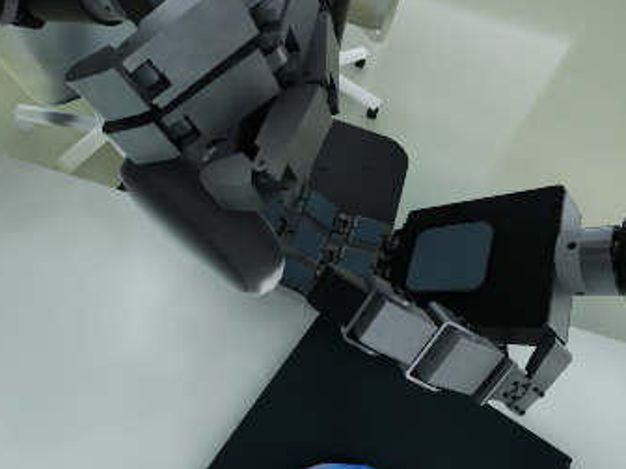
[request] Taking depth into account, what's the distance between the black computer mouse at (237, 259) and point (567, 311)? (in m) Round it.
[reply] distance from the black computer mouse at (237, 259) to point (567, 311) is roughly 0.21 m
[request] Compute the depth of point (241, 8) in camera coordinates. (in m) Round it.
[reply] From the look of it, point (241, 8) is 0.20 m from the camera.
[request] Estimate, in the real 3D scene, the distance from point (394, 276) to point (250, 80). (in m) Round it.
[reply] Point (250, 80) lies at a distance from point (394, 276) of about 0.20 m.
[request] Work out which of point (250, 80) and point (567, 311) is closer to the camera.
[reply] The nearer to the camera, of point (250, 80) and point (567, 311), is point (250, 80).
